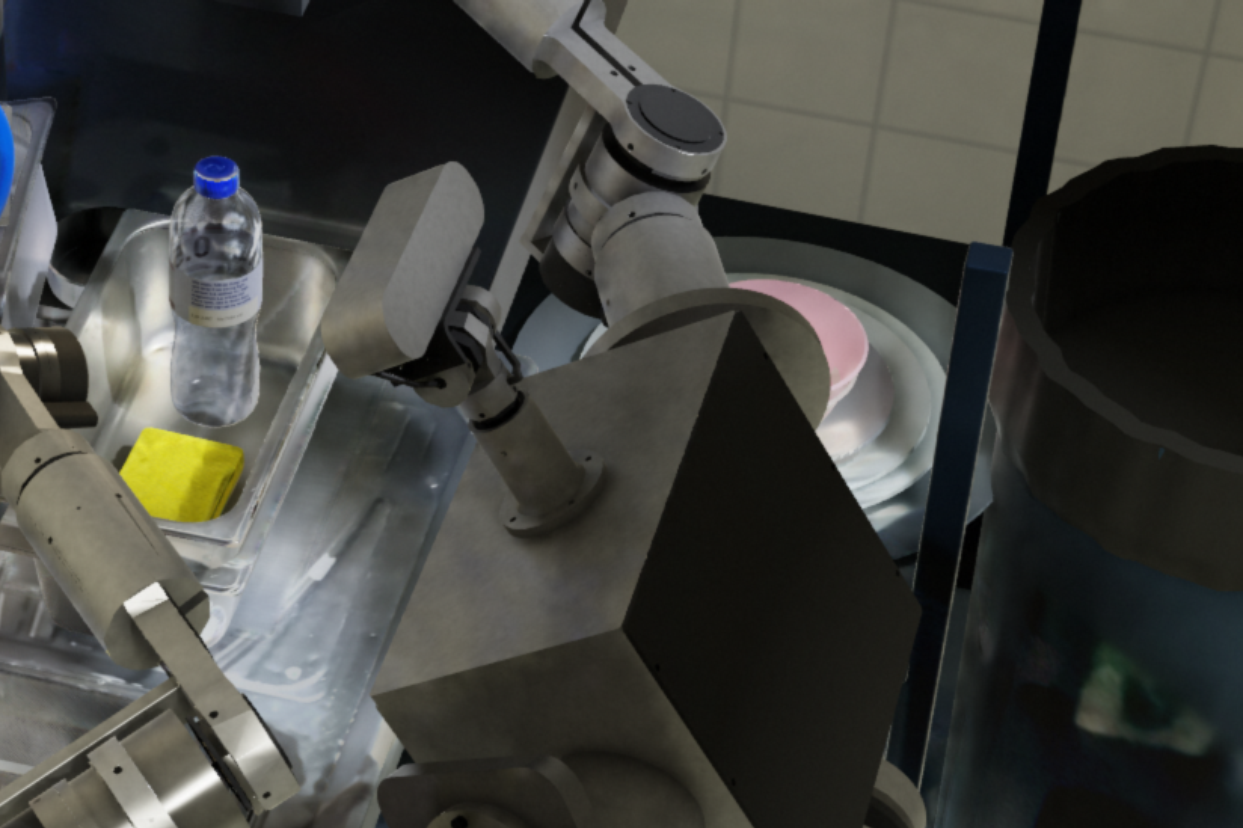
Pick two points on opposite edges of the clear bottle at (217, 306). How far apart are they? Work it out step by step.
Real size ≈ 6.2 cm
Edges: (170, 306), (260, 306)
Size in pixels = 260 - 170 = 90 px
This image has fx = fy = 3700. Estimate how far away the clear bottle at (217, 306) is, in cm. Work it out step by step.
Depth = focal length · real size / size in pixels = 3700 · 6.2 / 90 = 254.9 cm
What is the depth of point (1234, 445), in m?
3.19
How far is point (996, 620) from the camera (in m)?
3.29
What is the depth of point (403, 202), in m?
2.04
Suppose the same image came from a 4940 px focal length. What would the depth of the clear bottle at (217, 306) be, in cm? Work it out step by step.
Depth = focal length · real size / size in pixels = 4940 · 6.2 / 90 = 340.3 cm
